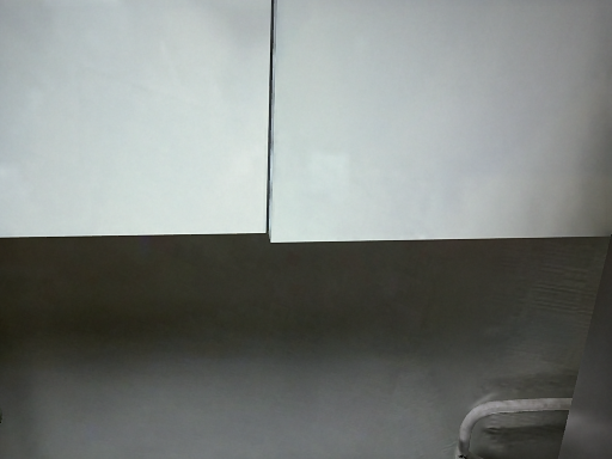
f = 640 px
camera-to-pixel x=44, y=222 distance - 51.1 centimeters
pixel x=72, y=206 distance from lens - 50.9 centimeters
pixel x=72, y=206–pixel x=502, y=179 distance - 35.8 centimeters
pixel x=502, y=179 camera range - 55.6 centimeters
pixel x=77, y=122 depth from viewpoint - 48.5 centimeters
pixel x=245, y=206 z distance from camera - 53.0 centimeters
lens-to-pixel x=403, y=102 distance - 51.6 centimeters
estimated depth of pixel x=389, y=220 - 55.4 centimeters
